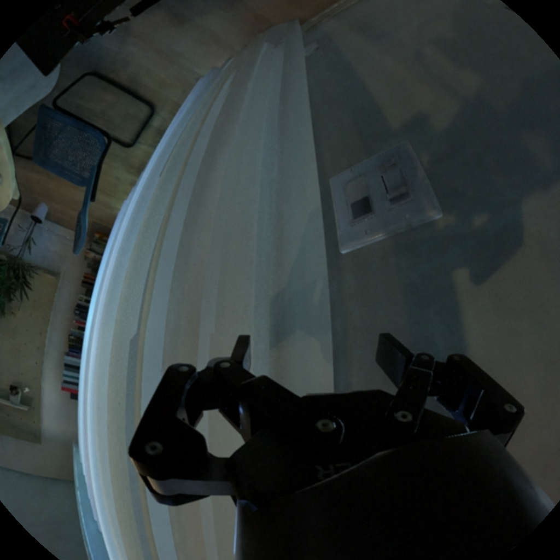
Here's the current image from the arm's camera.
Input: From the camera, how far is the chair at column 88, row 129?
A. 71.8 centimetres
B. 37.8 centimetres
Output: A. 71.8 centimetres
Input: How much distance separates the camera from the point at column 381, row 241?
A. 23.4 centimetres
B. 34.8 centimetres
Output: A. 23.4 centimetres
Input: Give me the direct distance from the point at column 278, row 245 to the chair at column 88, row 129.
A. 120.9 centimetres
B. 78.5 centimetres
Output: A. 120.9 centimetres
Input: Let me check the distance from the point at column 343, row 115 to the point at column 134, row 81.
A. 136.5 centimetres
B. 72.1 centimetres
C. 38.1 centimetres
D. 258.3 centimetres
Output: A. 136.5 centimetres
